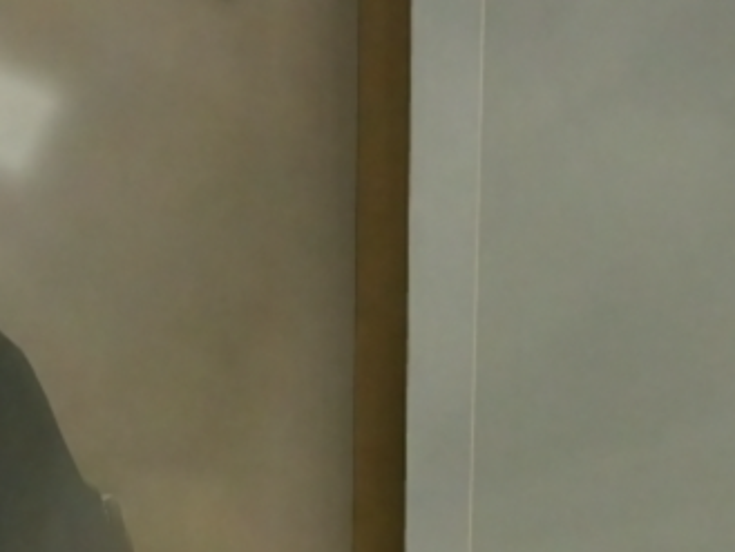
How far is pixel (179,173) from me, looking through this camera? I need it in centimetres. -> about 8.9 cm
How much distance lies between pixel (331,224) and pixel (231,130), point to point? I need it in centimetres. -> about 0.7 cm
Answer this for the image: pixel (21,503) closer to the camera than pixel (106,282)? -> yes
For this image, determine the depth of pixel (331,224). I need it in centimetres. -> about 9.0 cm
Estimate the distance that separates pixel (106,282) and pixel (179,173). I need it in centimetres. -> about 0.7 cm
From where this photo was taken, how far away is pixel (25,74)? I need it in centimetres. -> about 8.6 cm
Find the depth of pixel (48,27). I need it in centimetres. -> about 8.5 cm
